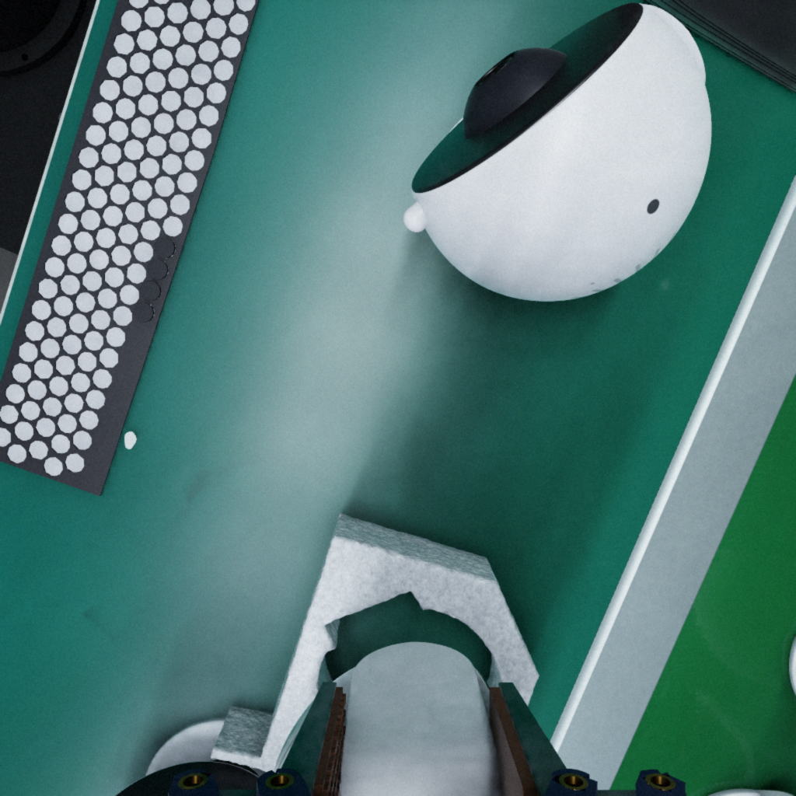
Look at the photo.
Which way should you move, and how far in each direction, so you point directly at the hexagonal block ring located at (400,560)?
A. left by 0.005 m, up by 0.025 m
B. left by 0.005 m, down by 0.025 m

A.

From the tips of the fingers, how far forward along the approach axis is the hexagonal block ring located at (400,560)?
A. 0.024 m
B. 0.101 m
C. 0.049 m
D. 0.012 m

B.

